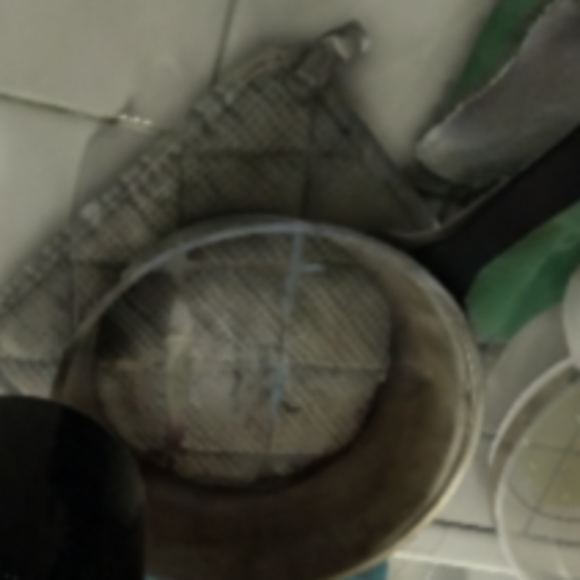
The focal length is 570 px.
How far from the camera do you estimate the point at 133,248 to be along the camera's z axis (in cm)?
22.7

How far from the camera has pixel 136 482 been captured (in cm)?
14.7

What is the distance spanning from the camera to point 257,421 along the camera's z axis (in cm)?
27.3

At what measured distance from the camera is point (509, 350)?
0.305 m

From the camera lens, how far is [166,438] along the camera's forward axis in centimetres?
26.6

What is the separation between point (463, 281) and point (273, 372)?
93 mm

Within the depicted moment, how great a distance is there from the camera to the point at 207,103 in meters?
0.215

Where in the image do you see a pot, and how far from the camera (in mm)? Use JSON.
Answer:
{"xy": [290, 526], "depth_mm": 265}

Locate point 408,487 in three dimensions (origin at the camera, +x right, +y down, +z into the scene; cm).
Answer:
(4.2, 8.1, 25.4)

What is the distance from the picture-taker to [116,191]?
0.219 m

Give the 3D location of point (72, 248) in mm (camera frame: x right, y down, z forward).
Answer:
(-95, -18, 224)

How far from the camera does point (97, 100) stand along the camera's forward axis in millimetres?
213
